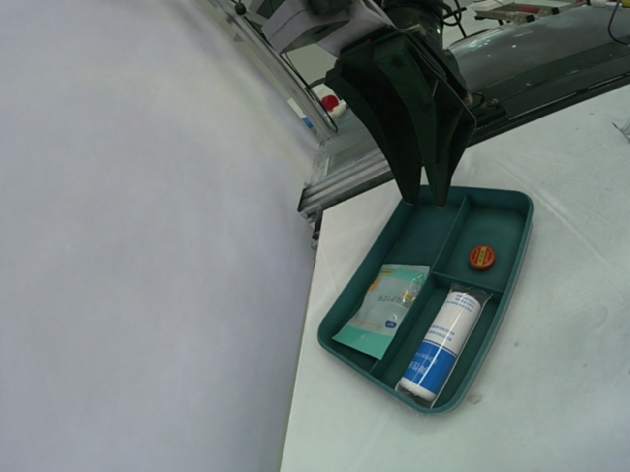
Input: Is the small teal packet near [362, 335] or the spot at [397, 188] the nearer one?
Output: The small teal packet near [362, 335]
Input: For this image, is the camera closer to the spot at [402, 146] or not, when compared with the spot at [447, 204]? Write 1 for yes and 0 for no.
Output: 1
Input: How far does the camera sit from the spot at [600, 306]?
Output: Around 12.4 cm
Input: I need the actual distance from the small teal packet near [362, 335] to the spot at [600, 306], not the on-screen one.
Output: Around 21.6 cm
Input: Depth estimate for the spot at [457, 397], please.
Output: Around 14.3 cm
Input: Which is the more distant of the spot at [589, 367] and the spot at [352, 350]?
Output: The spot at [352, 350]
